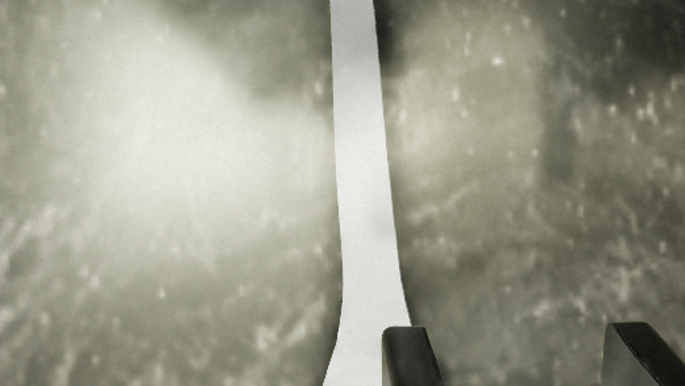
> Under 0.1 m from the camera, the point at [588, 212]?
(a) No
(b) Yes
a
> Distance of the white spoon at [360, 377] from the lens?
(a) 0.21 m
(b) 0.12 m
a
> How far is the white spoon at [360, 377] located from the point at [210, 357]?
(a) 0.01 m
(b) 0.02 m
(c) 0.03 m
c
